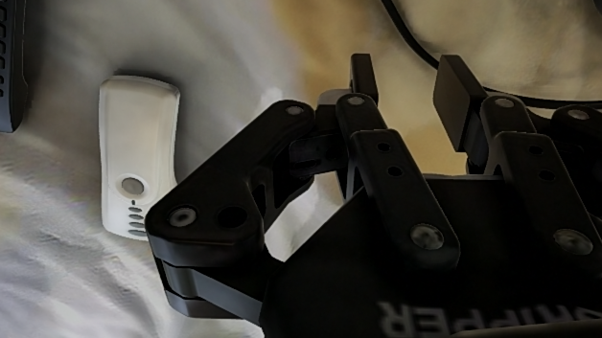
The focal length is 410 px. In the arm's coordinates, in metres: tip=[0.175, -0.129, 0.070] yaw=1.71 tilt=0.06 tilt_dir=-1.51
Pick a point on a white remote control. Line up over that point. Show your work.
White remote control: at (141, 148)
Spot straight below the gripper: (388, 13)
Error right in the picture ≈ -0.151 m
Error up in the picture ≈ -0.080 m
Picture right, in the arm's axes = (cos(yaw), sin(yaw)) = (cos(1.71), sin(1.71)) = (-0.139, 0.990)
Picture up, in the arm's axes = (-sin(yaw), cos(yaw)) = (-0.990, -0.139)
Move = error right * picture right + error up * picture up = -0.151 * (-0.139, 0.990) + (-0.080) * (-0.990, -0.139) = (0.100, -0.138) m
Target = tip + move = (0.175, -0.129) + (0.100, -0.138) = (0.275, -0.267) m
Distance to move = sqrt(0.100^2 + (-0.138)^2) = 0.170 m
Lined up before the move (within 0.02 m)? 0.170 >= 0.02, so no
